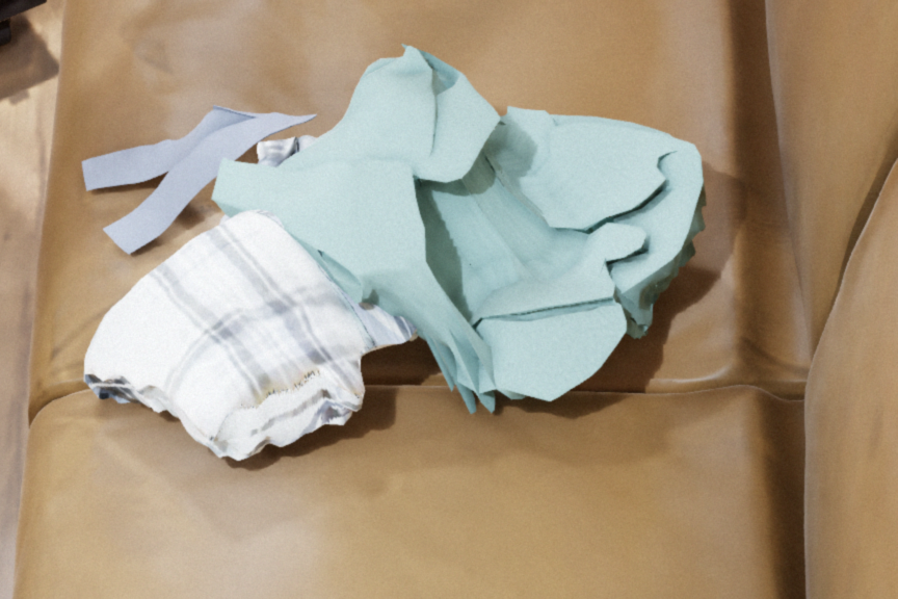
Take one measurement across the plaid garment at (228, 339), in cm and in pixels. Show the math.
Physical size ≈ 16.0 cm
Opposite edges: (146, 274), (335, 424)
Size in the image = √((335 - 146)² + (424 - 274)²) = 241 px
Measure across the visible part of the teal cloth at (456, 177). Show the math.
Physical size ≈ 25.4 cm
Opposite edges: (353, 93), (648, 332)
Size in the image = √((648 - 353)² + (332 - 93)²) = 380 px
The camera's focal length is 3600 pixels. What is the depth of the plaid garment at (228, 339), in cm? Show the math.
Depth = focal length · physical size / size in the image = 3600 · 16.0 / 241 = 239.0 cm
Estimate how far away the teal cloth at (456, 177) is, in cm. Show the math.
Depth = focal length · physical size / size in the image = 3600 · 25.4 / 380 = 240.6 cm
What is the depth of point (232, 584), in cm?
226.1
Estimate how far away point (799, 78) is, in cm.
245.7
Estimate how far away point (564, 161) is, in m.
2.428
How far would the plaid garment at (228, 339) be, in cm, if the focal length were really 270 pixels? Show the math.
Depth = focal length · physical size / size in the image = 270 · 16.0 / 241 = 17.9 cm
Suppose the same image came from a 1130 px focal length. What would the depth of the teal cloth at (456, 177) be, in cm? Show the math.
Depth = focal length · physical size / size in the image = 1130 · 25.4 / 380 = 75.5 cm
